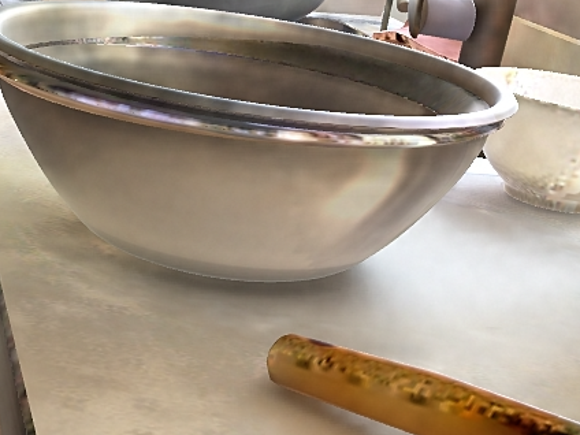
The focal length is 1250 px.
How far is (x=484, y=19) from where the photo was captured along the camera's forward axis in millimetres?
1212

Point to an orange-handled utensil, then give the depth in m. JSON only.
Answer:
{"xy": [318, 370], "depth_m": 0.449}

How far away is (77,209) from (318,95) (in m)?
0.195

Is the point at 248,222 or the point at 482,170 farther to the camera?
the point at 482,170

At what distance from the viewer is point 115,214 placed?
21.36 inches

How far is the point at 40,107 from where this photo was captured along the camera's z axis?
0.527m

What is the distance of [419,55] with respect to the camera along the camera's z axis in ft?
2.242

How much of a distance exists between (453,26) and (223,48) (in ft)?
1.736

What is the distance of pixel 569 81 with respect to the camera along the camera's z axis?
34.01 inches

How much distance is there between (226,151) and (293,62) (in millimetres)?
228

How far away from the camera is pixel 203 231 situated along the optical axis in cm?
53.0

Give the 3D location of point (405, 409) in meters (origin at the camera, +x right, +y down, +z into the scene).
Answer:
(0.039, 0.065, 0.424)

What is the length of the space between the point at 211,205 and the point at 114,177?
4.3 cm

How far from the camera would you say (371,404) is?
43.4 centimetres

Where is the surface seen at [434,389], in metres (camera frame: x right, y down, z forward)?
(0.048, 0.058, 0.422)

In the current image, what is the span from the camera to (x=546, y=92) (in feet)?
2.837

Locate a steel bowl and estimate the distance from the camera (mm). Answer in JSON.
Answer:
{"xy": [170, 147], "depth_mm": 499}
